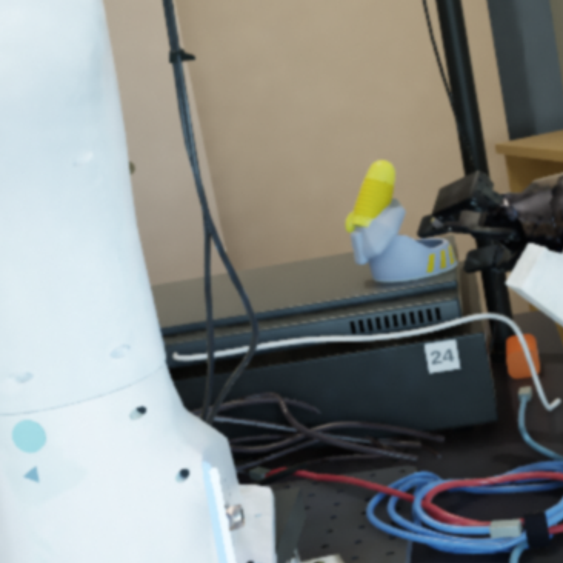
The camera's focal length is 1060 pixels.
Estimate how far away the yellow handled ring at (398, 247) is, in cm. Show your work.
Physical size ≈ 10.4 cm
Edge pixels: (358, 192), (421, 278)
Apparent size = √((421 − 358)² + (278 − 192)²) = 107 px
Distance from the camera = focal length × physical size ÷ apparent size = 1060 × 10.4 ÷ 107 = 103.0 cm
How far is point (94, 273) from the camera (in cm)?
54.4
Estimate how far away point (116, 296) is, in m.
0.556
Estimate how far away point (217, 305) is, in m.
1.091
